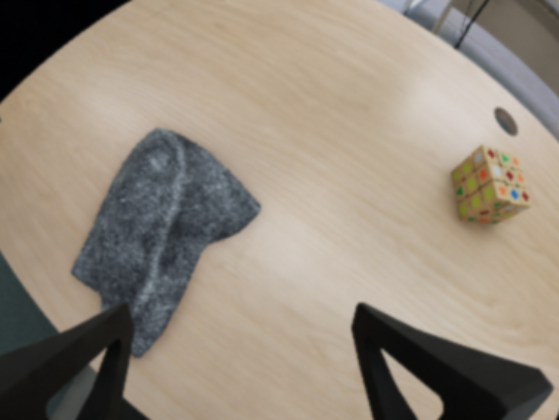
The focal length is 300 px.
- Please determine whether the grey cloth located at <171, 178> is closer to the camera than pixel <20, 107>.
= Yes
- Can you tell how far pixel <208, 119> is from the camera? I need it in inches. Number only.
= 10.7
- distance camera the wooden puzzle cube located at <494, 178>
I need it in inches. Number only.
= 8.7
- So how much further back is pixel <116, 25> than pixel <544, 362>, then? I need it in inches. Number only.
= 3.7
